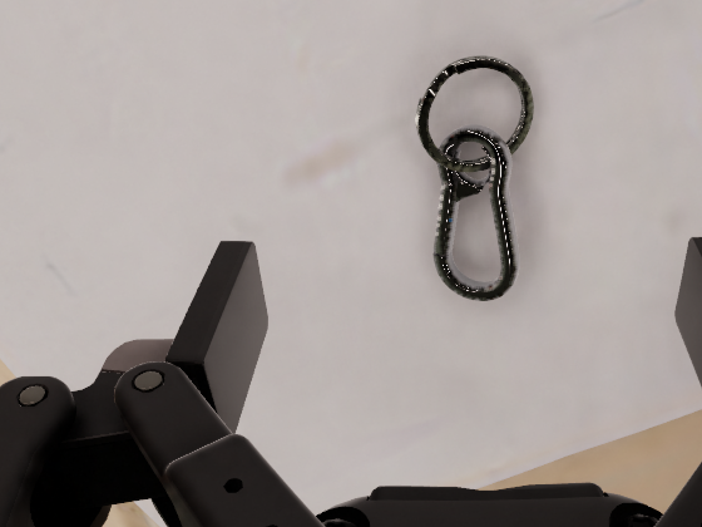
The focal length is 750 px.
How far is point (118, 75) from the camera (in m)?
0.184
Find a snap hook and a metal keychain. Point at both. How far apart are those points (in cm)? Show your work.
Snap hook: pixel (500, 197), depth ~ 18.3 cm
Metal keychain: pixel (518, 80), depth ~ 17.7 cm
Offset across the image ~ 2.8 cm
Depth offset = 18.3 - 17.7 = 0.6 cm
Straight-line distance = sqrt(offset across the image**2 + depth offset**2) = sqrt(2.8**2 + 0.6**2) = 2.9 cm
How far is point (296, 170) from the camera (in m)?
0.194
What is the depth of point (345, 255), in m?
0.205
